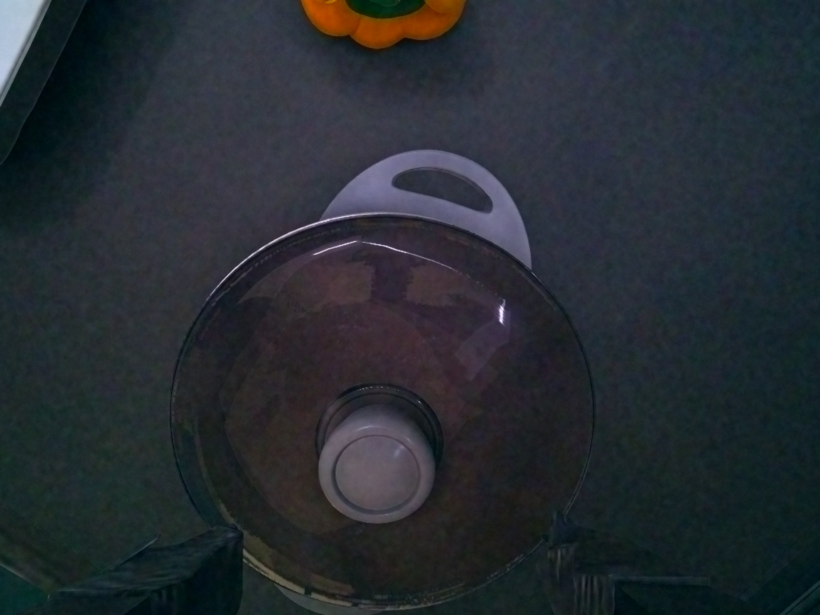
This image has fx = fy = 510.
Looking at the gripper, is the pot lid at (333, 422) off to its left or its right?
I'd say left.
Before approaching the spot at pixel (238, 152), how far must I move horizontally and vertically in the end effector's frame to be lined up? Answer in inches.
Aligning the claw with the spot at pixel (238, 152) in the end effector's frame takes 2.3 in to the left and 2.9 in up.
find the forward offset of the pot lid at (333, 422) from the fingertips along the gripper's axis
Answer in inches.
Approx. 1.5 in.
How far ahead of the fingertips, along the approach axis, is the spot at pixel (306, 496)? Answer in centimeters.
About 3.7 cm along the axis.
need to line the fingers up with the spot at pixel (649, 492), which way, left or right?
Right, as far as I can tell.
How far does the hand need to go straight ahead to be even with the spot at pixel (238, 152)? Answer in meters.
About 0.107 m along the axis.
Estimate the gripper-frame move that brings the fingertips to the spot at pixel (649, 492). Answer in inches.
Move 4.0 in to the right, 2.4 in down and 4.3 in forward.
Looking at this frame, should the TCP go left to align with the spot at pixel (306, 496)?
Yes.
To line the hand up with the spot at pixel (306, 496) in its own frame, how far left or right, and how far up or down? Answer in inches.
The sideways and vertical offset from the gripper's axis to the spot at pixel (306, 496) is 0.9 in to the left and 0.6 in down.
